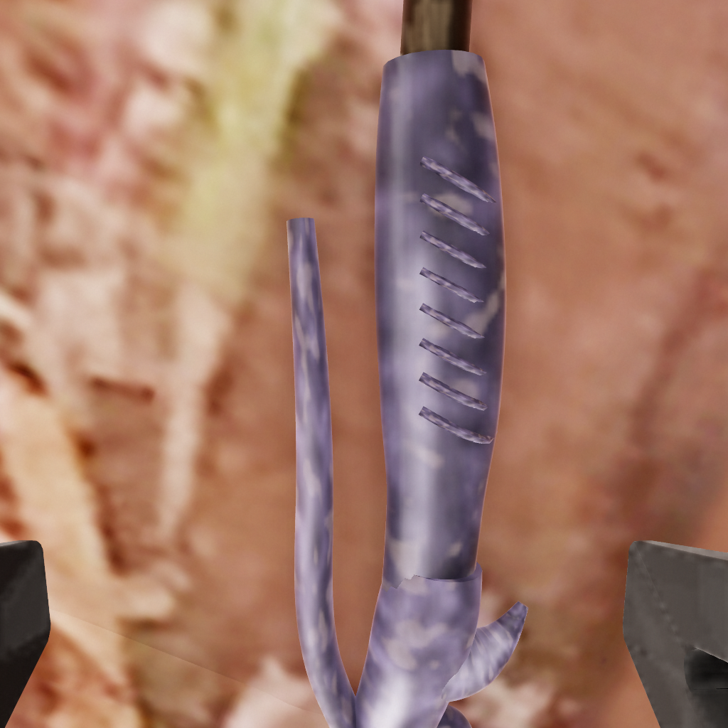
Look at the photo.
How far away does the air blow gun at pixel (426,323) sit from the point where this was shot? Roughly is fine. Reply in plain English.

About 12 centimetres.

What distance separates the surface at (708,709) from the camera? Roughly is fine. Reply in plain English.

6 centimetres from the camera.

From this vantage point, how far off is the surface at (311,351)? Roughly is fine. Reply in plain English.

It's 12 centimetres away.

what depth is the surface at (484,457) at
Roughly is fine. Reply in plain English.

Close to 13 centimetres.

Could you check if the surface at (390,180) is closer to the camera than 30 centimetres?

Yes.

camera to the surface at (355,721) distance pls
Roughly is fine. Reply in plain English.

14 centimetres or so.

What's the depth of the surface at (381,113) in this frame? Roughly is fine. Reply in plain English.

Close to 12 centimetres.

